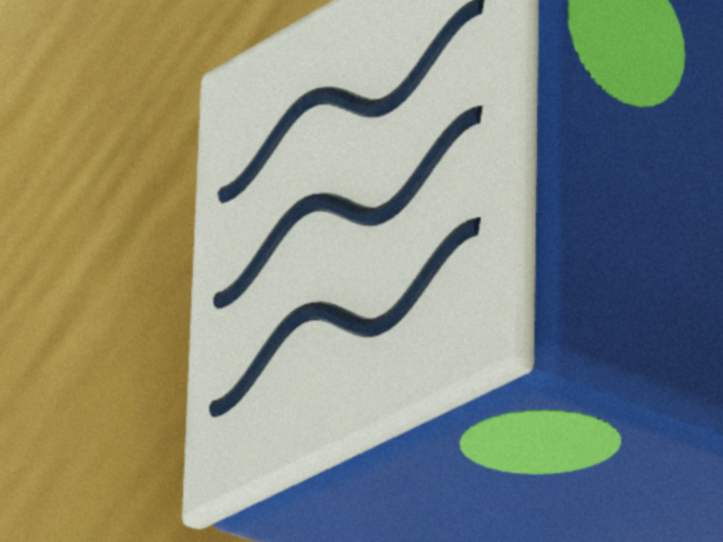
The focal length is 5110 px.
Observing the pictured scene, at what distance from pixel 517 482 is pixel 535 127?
0.130 ft

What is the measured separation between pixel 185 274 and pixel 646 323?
0.15 m

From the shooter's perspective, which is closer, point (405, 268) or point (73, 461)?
point (405, 268)

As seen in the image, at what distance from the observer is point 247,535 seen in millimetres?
552

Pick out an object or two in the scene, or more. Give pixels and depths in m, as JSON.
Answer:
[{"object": "puzzle cube", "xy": [558, 187], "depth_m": 0.523}]

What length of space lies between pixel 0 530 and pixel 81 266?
0.04 m

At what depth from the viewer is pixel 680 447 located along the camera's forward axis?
530 mm

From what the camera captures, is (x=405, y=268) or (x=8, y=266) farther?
(x=8, y=266)

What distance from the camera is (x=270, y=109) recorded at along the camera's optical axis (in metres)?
0.56

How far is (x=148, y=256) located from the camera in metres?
0.68

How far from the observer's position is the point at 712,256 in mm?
536

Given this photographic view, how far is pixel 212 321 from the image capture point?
557 millimetres

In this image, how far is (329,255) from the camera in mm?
543

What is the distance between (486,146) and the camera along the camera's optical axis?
0.53 meters

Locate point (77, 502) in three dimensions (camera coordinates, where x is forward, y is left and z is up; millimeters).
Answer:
(672, 37, -31)

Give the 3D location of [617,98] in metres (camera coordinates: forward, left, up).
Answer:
(0.533, -0.027, 0.018)

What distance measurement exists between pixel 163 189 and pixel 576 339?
16.7cm
